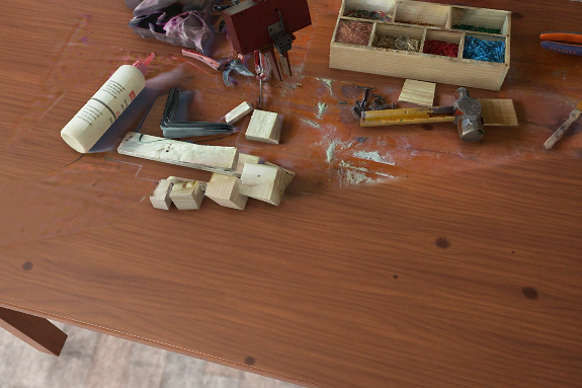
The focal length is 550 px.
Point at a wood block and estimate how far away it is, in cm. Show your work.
Pixel: (274, 178)
Edges: (242, 175), (286, 189)
Span in the image = √((286 − 242)² + (189 − 175)²) = 46 px
Physical span ≈ 7.9 cm
Distance = focal length × physical span / span in the image = 550 × 7.9 / 46 = 94.5 cm
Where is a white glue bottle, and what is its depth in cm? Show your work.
Pixel: (120, 91)
Edges: (70, 145), (138, 68)
Span in the image = √((138 − 70)² + (145 − 68)²) = 103 px
Physical span ≈ 19.0 cm
Distance = focal length × physical span / span in the image = 550 × 19.0 / 103 = 101.5 cm
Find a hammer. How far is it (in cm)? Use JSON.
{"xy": [467, 108], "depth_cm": 94.8}
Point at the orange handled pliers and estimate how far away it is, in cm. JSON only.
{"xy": [559, 47], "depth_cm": 101.7}
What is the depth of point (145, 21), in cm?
112.1
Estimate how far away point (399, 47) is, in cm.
103.3
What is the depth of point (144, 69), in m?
1.06
